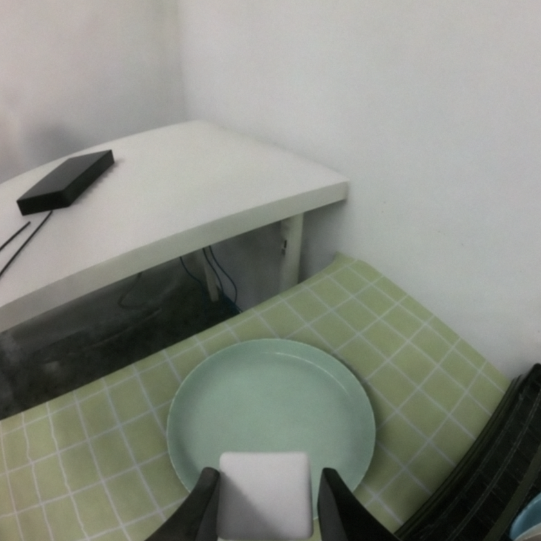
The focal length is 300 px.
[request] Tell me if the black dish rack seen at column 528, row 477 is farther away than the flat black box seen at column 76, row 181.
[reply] no
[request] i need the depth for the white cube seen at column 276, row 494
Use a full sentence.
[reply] From the viewpoint of this photo, the white cube seen at column 276, row 494 is 3.2 inches away.
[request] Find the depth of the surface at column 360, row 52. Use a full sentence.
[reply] The depth of the surface at column 360, row 52 is 12.5 inches.
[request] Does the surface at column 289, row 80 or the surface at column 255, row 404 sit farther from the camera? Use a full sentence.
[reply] Between the surface at column 289, row 80 and the surface at column 255, row 404, the greater distance from the camera belongs to the surface at column 289, row 80.
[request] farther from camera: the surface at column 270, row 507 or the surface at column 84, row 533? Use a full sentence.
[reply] Given the surface at column 270, row 507 and the surface at column 84, row 533, the farther one from the lens is the surface at column 84, row 533.
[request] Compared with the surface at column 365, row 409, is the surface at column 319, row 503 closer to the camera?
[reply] yes
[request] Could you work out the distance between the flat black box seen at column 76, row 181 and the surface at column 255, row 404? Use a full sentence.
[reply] The actual distance between the flat black box seen at column 76, row 181 and the surface at column 255, row 404 is close to 17.2 inches.
